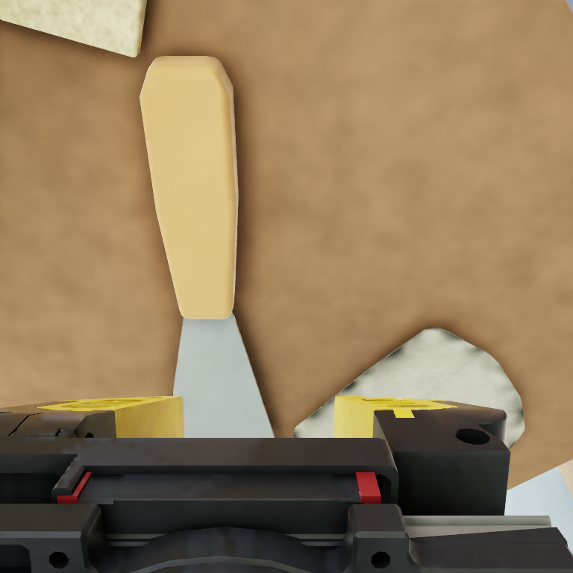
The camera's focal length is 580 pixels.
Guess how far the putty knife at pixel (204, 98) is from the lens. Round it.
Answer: 7 inches
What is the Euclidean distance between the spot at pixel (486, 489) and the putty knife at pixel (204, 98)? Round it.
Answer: 5 inches
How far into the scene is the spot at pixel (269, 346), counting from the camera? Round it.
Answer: 10 inches
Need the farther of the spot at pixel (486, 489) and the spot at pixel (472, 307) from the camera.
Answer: The spot at pixel (472, 307)
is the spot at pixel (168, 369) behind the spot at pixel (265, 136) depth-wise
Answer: Yes
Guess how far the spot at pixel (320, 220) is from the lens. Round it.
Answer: 9 inches
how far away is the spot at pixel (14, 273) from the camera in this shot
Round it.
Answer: 9 inches
